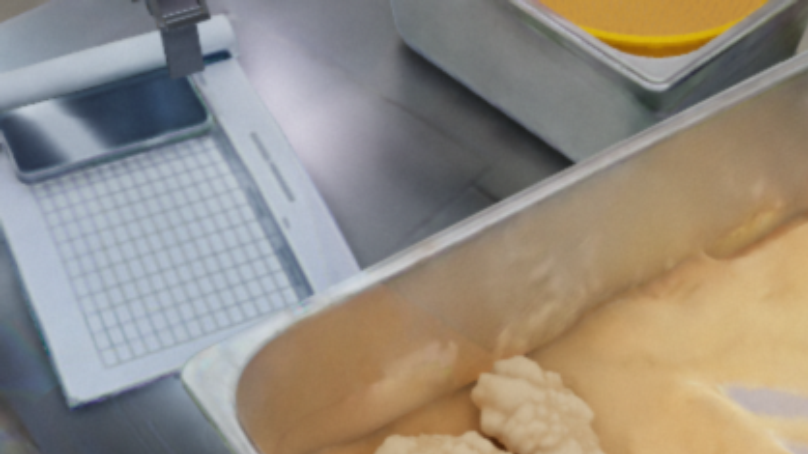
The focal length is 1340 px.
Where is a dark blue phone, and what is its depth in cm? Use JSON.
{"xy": [111, 132], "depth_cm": 96.8}
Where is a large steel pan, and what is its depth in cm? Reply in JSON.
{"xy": [607, 234], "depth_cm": 82.9}
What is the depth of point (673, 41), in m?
0.896
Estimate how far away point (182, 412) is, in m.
0.844
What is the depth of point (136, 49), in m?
1.019
